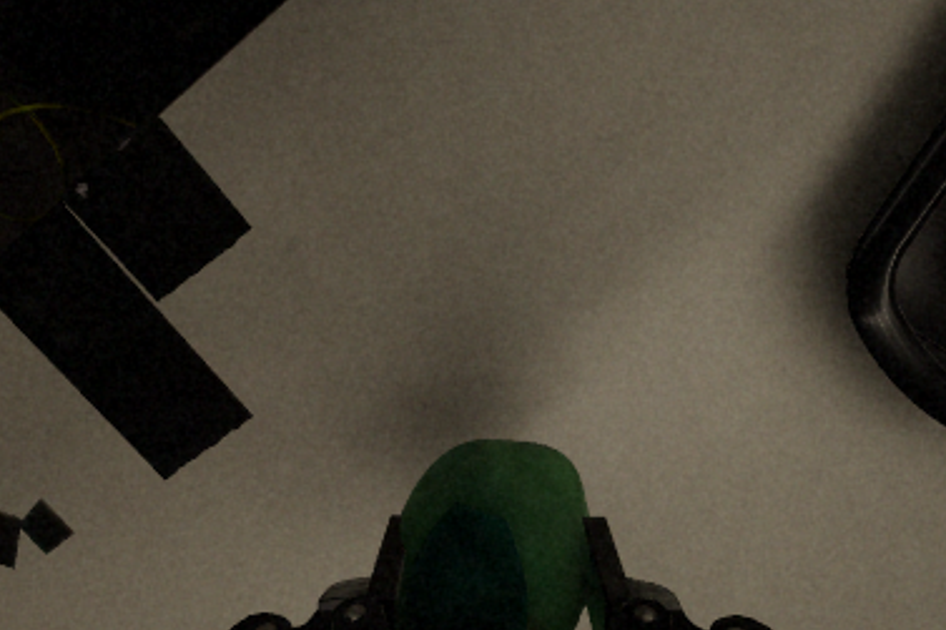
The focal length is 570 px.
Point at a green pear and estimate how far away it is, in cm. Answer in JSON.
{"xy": [488, 525], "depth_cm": 14.0}
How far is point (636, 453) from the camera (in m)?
0.246
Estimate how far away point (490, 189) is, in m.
0.217
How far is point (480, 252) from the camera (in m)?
0.223
